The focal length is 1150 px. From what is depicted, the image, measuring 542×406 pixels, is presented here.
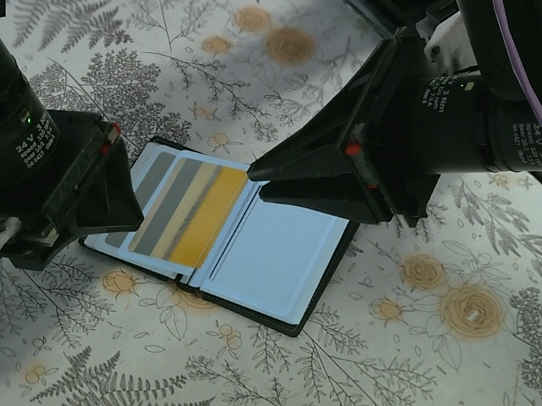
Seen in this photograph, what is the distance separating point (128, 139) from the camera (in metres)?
0.82

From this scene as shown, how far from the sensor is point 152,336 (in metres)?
0.72

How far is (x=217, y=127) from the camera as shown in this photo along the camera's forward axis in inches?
32.60

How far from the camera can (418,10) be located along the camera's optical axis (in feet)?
2.86

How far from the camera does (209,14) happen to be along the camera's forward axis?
0.90 metres

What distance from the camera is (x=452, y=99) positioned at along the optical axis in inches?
25.52

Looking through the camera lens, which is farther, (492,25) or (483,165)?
(483,165)

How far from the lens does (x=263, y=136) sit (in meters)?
0.82

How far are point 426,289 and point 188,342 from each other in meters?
0.16

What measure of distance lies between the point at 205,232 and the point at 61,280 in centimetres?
9.9

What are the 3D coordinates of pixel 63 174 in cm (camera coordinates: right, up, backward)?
(-11.6, 1.6, -64.1)

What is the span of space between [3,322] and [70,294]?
0.149ft

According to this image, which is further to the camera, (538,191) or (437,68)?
(538,191)

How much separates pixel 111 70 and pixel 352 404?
1.062 ft

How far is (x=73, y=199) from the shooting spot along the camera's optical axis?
0.66 metres

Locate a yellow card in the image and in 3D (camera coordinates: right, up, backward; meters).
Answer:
(197, 236), at (-0.048, -0.022, -0.751)

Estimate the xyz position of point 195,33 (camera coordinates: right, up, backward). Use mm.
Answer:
(-58, 131, -885)

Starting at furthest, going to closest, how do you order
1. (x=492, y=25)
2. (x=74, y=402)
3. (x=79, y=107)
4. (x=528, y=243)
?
1. (x=79, y=107)
2. (x=528, y=243)
3. (x=74, y=402)
4. (x=492, y=25)
